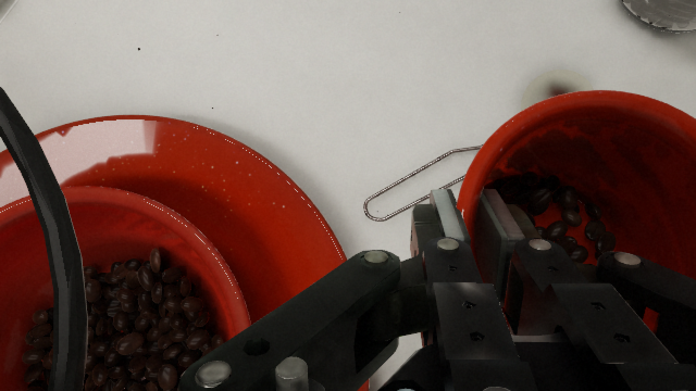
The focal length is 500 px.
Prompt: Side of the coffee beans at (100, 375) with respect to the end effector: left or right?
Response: Left

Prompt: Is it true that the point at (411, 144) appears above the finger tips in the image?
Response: Yes

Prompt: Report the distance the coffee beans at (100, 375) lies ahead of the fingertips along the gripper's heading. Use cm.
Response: 3.6 cm

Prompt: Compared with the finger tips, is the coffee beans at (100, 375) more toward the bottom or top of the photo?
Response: Bottom

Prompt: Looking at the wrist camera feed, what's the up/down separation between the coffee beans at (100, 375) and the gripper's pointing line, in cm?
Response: 10.8 cm down

